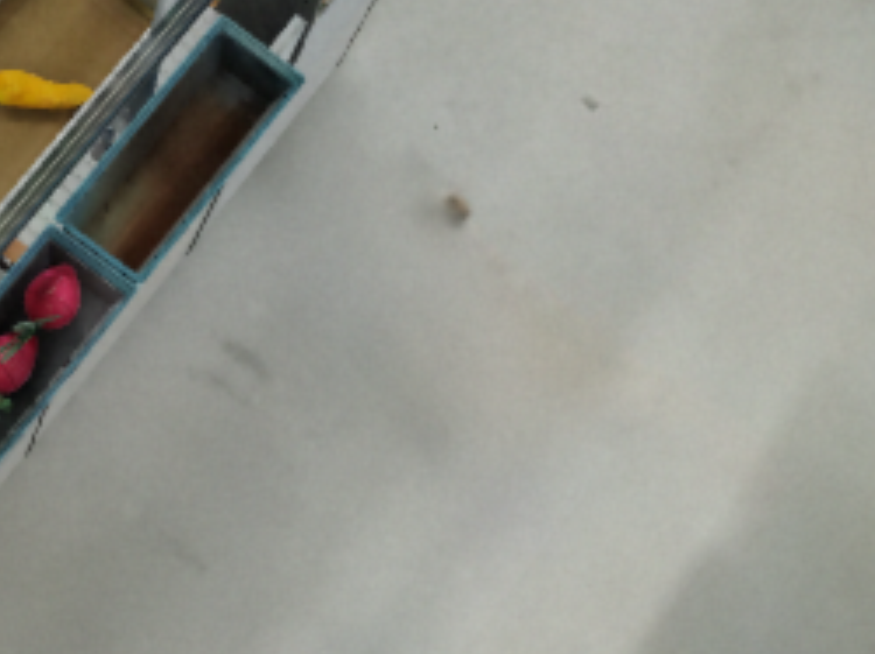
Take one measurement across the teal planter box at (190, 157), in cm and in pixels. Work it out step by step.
Real size ≈ 10.0 cm
Opposite edges: (138, 115), (223, 184)
Size in the image = √((223 − 138)² + (184 − 115)²) = 109 px
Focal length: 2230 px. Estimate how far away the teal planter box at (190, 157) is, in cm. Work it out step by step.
Distance from the camera = focal length × real size / size in the image = 2230 × 10.0 / 109 = 204.6 cm
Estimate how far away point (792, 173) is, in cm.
300.7
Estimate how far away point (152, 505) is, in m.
2.722
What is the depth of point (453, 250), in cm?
288.0
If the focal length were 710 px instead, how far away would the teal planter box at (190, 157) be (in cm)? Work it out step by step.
Distance from the camera = focal length × real size / size in the image = 710 × 10.0 / 109 = 65.1 cm
